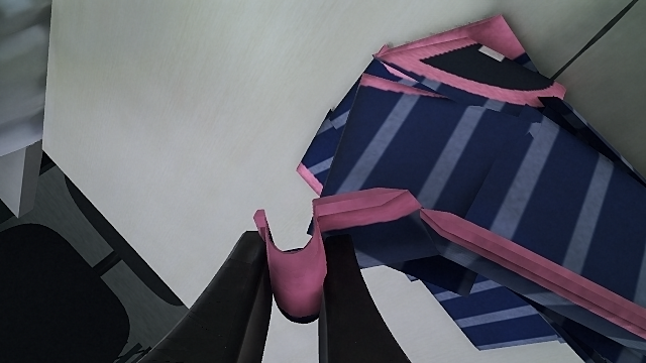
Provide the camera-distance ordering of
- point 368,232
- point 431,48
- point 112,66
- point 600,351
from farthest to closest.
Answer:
point 112,66 → point 431,48 → point 600,351 → point 368,232

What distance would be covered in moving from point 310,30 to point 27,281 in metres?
1.414

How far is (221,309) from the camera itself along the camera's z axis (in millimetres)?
118

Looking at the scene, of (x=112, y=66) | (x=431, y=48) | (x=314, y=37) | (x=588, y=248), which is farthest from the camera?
(x=112, y=66)

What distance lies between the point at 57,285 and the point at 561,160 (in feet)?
5.144

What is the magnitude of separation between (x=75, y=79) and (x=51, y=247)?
3.524 ft

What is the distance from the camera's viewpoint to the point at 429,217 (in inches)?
5.08

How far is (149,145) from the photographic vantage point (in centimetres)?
62.4

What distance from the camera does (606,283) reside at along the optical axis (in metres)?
0.198

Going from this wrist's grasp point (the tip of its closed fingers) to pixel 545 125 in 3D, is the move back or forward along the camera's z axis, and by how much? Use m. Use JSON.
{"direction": "forward", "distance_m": 0.082}

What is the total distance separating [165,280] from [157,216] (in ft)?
0.472

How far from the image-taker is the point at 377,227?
14.4 centimetres

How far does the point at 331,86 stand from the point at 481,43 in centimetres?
12.4

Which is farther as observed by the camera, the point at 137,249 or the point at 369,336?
the point at 137,249

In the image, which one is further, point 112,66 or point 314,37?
point 112,66

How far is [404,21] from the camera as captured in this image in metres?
0.342

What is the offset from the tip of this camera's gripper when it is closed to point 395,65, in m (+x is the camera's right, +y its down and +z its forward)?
(0.036, -0.069, 0.097)

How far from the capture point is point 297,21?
394 millimetres

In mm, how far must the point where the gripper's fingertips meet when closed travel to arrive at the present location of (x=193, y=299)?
674

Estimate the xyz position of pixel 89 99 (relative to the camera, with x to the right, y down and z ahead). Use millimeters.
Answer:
(-255, -90, 653)

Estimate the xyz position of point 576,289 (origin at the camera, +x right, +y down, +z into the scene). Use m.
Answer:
(0.055, 0.023, 0.129)

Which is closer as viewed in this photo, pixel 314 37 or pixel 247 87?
pixel 314 37

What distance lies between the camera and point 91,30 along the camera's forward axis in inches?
22.37

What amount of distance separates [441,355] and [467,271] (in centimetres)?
34.1

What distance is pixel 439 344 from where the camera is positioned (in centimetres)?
49.7

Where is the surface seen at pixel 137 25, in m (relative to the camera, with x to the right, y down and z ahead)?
(-0.159, -0.134, 0.514)

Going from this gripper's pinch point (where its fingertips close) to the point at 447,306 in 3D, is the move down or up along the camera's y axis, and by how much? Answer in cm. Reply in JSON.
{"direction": "down", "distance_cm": 7.3}
